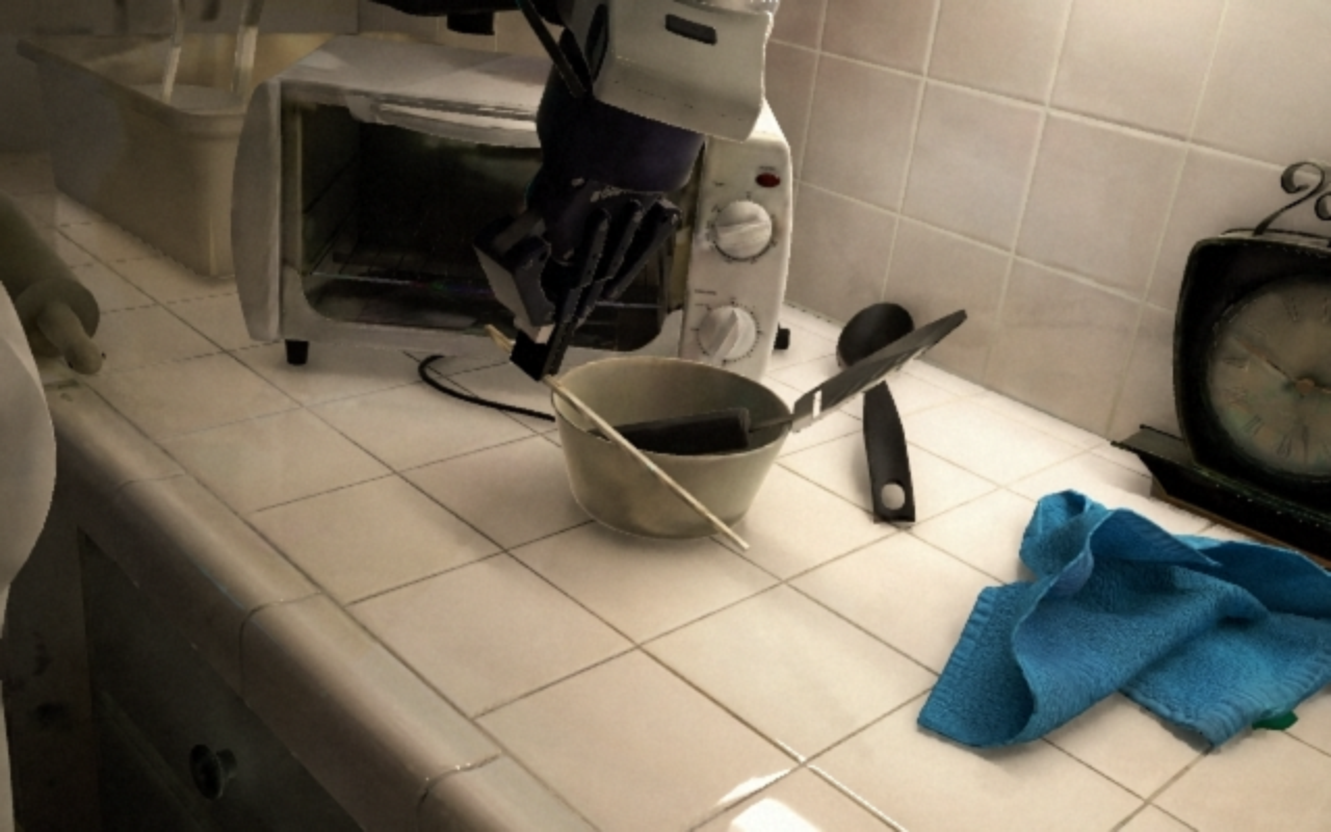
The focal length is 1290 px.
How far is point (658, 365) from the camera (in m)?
0.832
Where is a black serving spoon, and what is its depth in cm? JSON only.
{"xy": [891, 456], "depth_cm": 83.9}
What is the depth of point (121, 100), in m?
1.043
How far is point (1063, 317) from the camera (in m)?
0.974
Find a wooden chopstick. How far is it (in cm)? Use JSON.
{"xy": [668, 483], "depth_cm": 62.0}
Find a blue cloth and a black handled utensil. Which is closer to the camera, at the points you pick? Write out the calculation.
Blue cloth: at (1169, 627), depth ≈ 67.6 cm
Black handled utensil: at (699, 433), depth ≈ 76.0 cm
Compare the depths: 67.6 < 76.0
Closer: blue cloth
